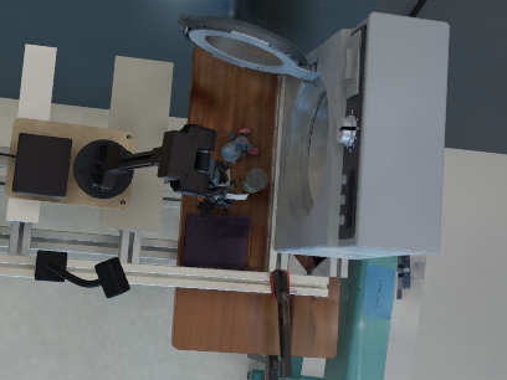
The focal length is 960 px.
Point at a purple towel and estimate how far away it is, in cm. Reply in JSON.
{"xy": [214, 235], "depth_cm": 185.0}
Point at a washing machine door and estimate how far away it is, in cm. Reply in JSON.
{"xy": [239, 42], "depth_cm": 165.9}
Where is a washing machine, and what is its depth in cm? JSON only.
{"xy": [380, 173], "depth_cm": 145.0}
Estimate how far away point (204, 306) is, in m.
1.83
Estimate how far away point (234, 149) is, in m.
1.87
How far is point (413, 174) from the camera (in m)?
1.46
